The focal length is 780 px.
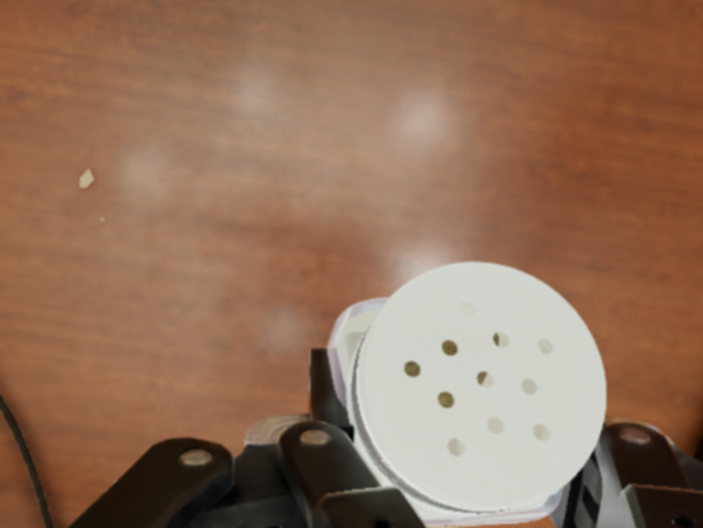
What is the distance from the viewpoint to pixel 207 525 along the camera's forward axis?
0.113 meters

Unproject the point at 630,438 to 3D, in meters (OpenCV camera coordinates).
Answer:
(0.045, 0.028, 0.127)

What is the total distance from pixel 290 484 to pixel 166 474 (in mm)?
18

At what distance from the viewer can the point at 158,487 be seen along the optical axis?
0.107 m

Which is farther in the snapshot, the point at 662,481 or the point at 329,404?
the point at 329,404

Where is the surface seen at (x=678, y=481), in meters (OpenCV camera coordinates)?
(0.048, 0.032, 0.115)

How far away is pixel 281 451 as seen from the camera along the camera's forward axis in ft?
0.395

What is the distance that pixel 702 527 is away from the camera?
98 mm

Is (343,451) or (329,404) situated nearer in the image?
(343,451)

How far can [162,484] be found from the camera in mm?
108

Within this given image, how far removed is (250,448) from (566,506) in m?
0.058

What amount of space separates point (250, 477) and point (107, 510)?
0.025 meters

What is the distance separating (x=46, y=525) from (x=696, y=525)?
0.302 m

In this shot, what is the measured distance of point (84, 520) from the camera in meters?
0.099

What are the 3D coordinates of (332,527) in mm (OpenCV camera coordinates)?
(-2, 32, 95)

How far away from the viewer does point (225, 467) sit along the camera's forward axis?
114mm

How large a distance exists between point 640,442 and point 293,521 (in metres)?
0.057

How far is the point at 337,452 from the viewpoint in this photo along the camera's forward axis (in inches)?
4.67

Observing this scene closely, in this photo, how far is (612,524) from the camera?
11.2 centimetres

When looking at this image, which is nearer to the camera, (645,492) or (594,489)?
(645,492)
